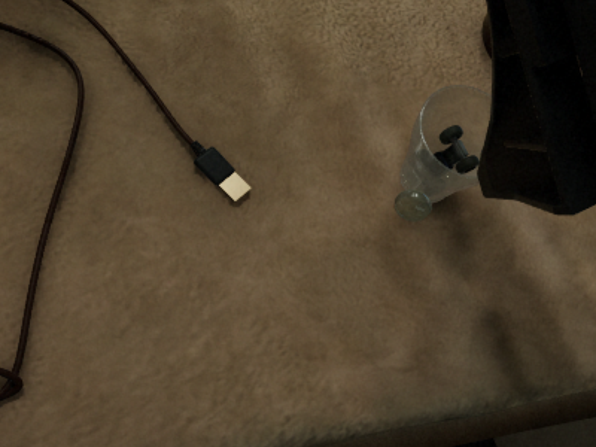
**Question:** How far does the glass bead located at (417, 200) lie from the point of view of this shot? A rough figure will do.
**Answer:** 38 cm

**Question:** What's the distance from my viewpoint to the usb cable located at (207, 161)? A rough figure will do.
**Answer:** 38 cm

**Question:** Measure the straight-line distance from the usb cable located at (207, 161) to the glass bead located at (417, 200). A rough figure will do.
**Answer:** 11 cm

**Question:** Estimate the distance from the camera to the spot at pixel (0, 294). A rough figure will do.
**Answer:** 34 cm

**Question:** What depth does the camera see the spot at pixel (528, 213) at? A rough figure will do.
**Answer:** 42 cm

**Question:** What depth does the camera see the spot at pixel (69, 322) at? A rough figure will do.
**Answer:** 34 cm

